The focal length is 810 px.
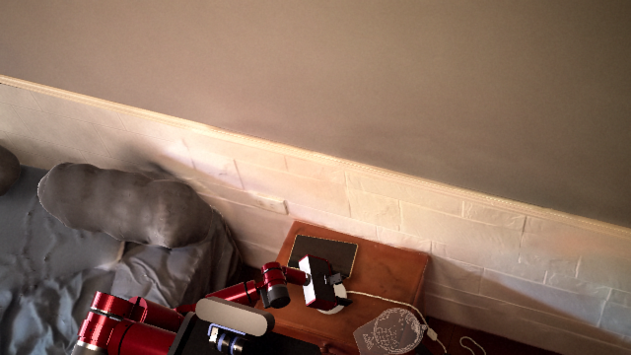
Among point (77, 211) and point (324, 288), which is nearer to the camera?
point (324, 288)

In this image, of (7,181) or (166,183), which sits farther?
(7,181)

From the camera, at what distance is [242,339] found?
1.618 metres

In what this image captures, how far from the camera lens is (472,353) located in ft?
9.239

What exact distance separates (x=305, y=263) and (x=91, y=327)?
2.237 ft

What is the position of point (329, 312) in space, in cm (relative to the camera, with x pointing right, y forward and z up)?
(4.2, 241.4, -39.9)

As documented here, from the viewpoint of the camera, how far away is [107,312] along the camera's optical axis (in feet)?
6.330

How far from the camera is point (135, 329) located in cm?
188.5

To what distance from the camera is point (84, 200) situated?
260.1 cm

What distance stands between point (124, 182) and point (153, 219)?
0.177 metres

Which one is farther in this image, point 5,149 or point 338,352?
point 5,149

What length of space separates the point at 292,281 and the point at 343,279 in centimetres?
22.5

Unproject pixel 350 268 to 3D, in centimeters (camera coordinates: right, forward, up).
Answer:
(10.7, 249.3, -27.9)

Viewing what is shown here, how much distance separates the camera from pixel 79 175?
104.08 inches

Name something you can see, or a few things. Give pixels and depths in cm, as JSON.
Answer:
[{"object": "clear acrylic globe plate", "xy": [384, 339], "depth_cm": 235.5}, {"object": "white lamp cord", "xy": [433, 332], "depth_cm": 256.6}, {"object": "grey pillow", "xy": [105, 205], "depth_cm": 257.7}]

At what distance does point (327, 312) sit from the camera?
241.5 cm

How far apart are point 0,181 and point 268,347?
1.446 metres

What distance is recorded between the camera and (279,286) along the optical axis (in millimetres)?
2189
